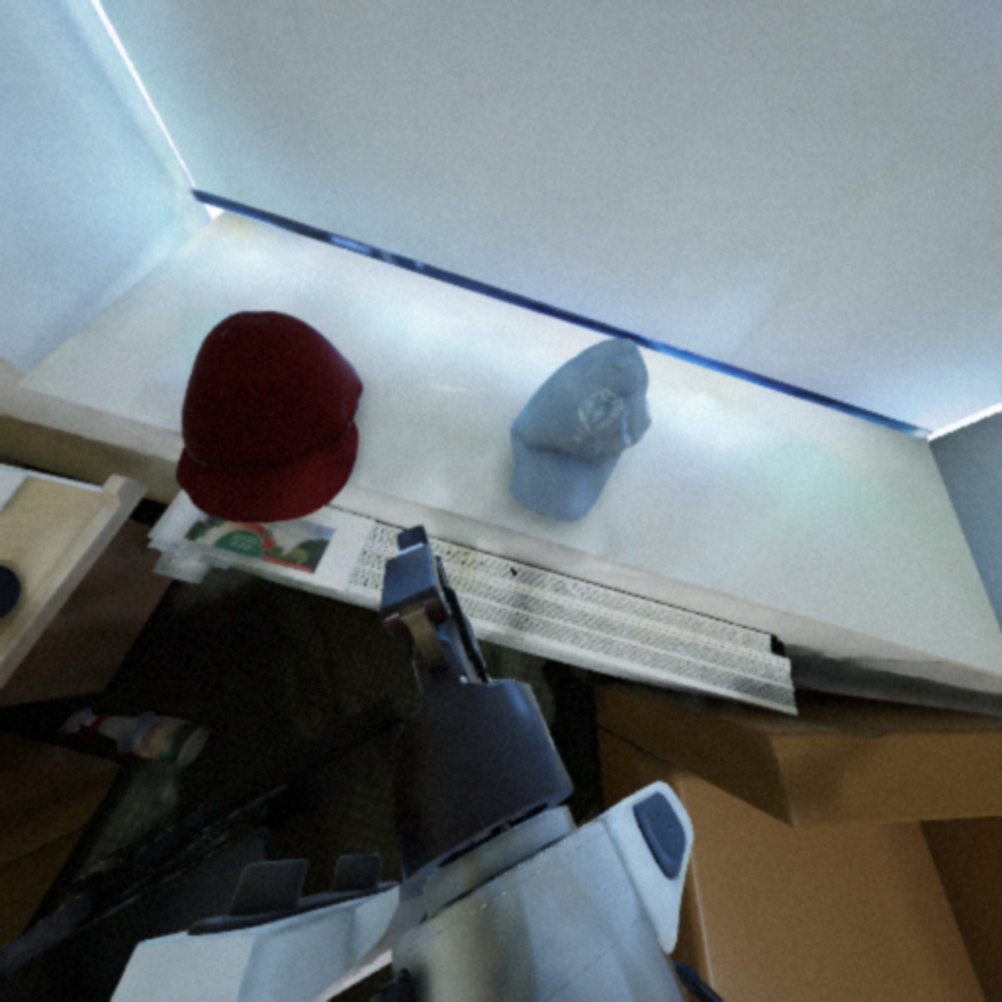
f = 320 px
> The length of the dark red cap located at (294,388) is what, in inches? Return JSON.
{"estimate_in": 9.0}
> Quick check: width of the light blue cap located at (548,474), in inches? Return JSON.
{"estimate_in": 5.3}
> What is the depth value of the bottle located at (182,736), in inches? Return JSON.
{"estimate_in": 31.6}
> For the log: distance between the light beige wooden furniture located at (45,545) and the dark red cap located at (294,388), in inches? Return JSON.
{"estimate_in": 14.6}
